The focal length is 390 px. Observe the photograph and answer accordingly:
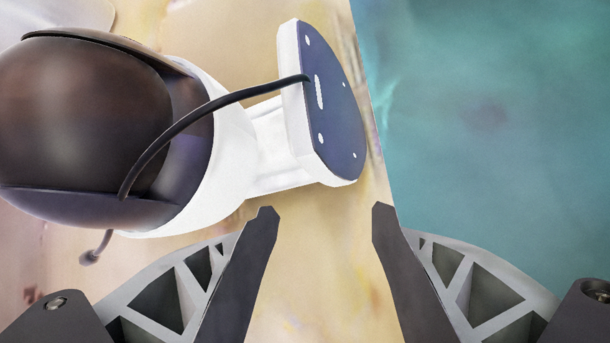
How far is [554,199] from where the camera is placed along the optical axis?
224mm

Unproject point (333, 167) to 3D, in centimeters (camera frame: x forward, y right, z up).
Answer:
(18.8, 1.4, 0.2)

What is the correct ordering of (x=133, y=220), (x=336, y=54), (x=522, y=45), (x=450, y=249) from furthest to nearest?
(x=336, y=54) > (x=522, y=45) > (x=133, y=220) > (x=450, y=249)

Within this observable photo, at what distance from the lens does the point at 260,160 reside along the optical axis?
250mm

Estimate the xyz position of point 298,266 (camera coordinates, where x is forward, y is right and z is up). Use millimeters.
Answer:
(263, -4, -65)

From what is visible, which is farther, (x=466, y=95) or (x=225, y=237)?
(x=466, y=95)

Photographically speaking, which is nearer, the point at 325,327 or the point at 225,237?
the point at 225,237

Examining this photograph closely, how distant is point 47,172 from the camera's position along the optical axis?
156 mm

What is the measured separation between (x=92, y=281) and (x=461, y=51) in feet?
1.108

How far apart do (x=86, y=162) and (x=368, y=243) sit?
167 mm

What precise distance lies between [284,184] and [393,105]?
0.096m

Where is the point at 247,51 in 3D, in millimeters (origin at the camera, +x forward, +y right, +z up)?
(314, -47, 98)

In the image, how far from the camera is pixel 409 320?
8.9cm

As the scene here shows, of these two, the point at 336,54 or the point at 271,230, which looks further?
the point at 336,54

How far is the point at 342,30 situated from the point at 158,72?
144 mm

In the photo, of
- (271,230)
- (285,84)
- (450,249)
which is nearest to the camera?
(450,249)

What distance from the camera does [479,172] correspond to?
0.242 m

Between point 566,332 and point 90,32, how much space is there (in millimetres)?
198

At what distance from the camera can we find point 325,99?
19.9 cm

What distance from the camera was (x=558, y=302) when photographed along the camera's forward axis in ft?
0.214

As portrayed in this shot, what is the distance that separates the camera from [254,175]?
0.248 m

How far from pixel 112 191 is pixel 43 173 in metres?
0.027

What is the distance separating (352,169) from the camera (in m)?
0.216
